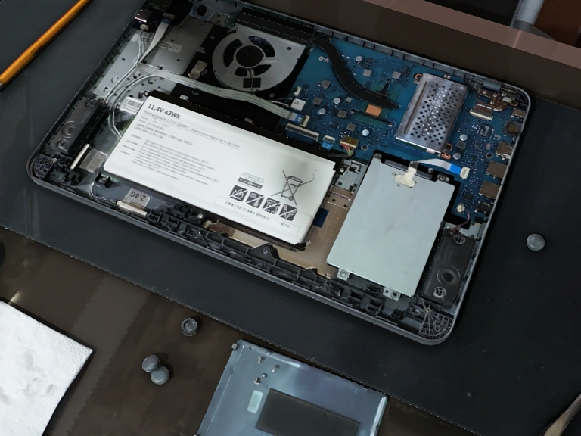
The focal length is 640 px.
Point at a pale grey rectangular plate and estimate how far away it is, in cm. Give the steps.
Pixel: (393, 261)
Opposite edges: (349, 210), (433, 242)
Size in the image = √((433 − 349)² + (242 − 210)²) = 90 px
Real size ≈ 7.1 cm
Distance from the camera = focal length × real size / size in the image = 640 × 7.1 / 90 = 50.5 cm
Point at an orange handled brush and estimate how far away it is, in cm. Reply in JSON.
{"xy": [18, 63], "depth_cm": 60.4}
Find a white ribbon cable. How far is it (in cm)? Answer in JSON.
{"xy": [437, 162], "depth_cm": 53.1}
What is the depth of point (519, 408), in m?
0.46
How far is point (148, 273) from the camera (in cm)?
51.5
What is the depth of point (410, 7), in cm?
63.5
